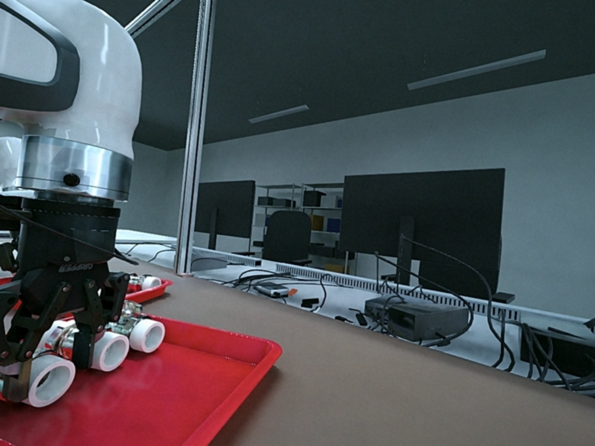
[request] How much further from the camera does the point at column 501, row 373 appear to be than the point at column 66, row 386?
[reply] 15.0 centimeters
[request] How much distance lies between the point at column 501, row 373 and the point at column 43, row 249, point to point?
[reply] 61.3 centimeters
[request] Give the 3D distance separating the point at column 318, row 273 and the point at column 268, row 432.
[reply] 90.3 centimeters
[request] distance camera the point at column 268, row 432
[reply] 26.2 centimeters
